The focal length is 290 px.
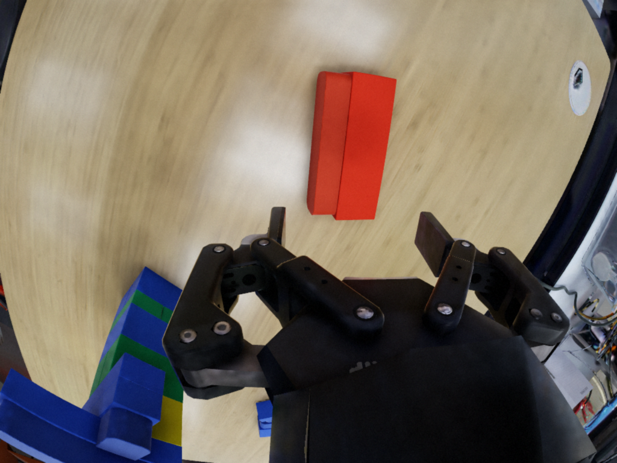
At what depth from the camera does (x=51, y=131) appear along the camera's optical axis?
0.180 meters

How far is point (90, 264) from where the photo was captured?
25.0 cm

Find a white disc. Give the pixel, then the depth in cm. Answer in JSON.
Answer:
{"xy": [582, 100], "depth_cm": 28.7}

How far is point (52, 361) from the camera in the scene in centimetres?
30.0

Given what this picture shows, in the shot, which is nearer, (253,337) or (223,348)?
(223,348)

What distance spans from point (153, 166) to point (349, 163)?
16.8cm

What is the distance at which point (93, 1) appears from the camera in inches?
5.49

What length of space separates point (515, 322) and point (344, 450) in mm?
85

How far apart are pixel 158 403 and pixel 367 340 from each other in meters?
0.145

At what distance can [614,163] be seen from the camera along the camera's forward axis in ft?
1.152

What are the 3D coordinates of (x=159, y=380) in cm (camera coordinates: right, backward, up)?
(-9.6, -15.4, -9.6)

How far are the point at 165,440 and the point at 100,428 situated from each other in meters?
0.050

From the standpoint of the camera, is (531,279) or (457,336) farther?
(531,279)

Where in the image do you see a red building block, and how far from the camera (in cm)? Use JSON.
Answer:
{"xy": [336, 158], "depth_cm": 22.9}

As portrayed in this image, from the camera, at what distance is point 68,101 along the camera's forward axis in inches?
6.88

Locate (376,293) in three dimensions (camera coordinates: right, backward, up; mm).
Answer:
(23, -97, -22)

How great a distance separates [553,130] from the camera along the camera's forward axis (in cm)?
30.3

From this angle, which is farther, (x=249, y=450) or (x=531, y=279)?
(x=249, y=450)

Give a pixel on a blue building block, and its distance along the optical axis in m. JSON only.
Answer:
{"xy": [132, 439], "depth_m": 0.108}

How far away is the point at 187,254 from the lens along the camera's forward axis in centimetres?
27.3
